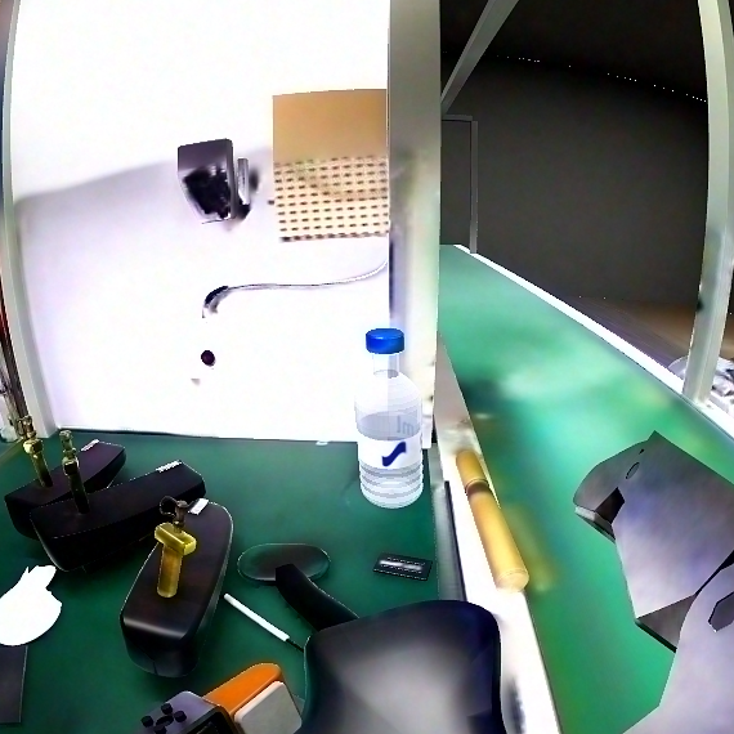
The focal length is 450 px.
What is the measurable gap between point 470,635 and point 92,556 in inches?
13.15

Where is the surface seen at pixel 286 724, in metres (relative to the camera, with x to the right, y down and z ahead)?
(-0.030, 0.124, 0.121)

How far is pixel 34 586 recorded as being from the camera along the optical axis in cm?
31.9

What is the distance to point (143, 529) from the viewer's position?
382mm

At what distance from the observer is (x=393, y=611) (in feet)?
0.94

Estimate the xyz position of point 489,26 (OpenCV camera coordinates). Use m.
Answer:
(0.374, -1.088, 1.115)

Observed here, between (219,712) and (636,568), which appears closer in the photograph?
(636,568)

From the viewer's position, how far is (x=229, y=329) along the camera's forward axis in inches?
22.21

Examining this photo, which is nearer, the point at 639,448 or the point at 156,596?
the point at 639,448

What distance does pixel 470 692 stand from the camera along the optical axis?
215 mm

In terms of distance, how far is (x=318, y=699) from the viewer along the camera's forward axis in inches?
9.08

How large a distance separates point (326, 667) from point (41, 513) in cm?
29.5

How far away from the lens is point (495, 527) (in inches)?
14.54

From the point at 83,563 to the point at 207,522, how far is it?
13.2 cm

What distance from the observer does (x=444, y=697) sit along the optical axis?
8.45 inches

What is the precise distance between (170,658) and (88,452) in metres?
0.35

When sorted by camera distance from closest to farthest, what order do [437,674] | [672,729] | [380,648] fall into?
[672,729]
[437,674]
[380,648]
